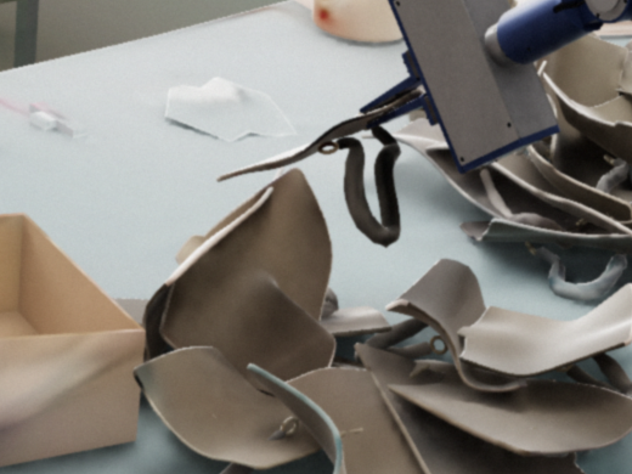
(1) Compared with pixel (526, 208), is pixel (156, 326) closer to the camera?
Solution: Yes
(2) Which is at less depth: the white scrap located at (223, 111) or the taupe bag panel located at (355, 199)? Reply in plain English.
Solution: Between the white scrap located at (223, 111) and the taupe bag panel located at (355, 199), the one more in the foreground is the taupe bag panel.
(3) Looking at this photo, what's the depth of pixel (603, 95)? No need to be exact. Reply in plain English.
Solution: Looking through the camera, pixel (603, 95) is about 2.4 meters away.
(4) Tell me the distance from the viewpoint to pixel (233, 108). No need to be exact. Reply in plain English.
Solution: Pixel (233, 108) lies at roughly 2.4 meters from the camera.
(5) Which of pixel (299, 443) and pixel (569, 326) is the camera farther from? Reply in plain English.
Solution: Of pixel (299, 443) and pixel (569, 326), the one with the larger depth is pixel (569, 326).
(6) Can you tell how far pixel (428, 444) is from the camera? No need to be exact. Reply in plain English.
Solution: As far as I can tell, pixel (428, 444) is 1.6 meters from the camera.
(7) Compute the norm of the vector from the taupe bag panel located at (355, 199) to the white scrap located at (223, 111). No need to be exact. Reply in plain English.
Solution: The estimated distance from the white scrap located at (223, 111) to the taupe bag panel located at (355, 199) is 0.7 meters.
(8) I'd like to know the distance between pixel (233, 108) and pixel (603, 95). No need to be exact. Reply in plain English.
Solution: A straight line from pixel (233, 108) to pixel (603, 95) would be 0.5 meters long.
